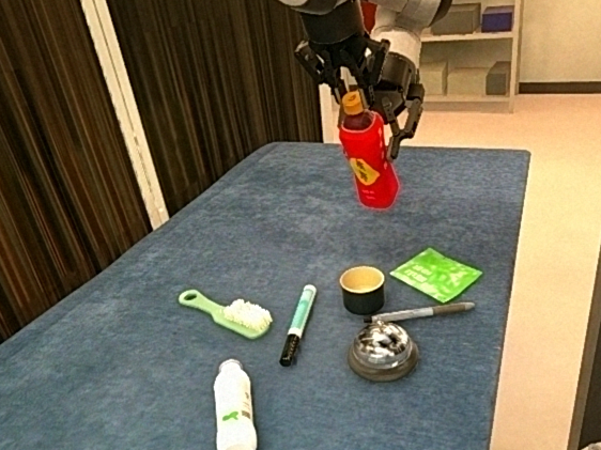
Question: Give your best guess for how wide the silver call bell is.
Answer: approx. 72 millimeters

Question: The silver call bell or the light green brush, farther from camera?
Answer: the light green brush

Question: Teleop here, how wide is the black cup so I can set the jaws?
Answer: approx. 57 millimeters

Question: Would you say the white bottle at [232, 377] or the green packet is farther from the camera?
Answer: the green packet

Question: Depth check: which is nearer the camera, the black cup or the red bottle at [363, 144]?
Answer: the black cup

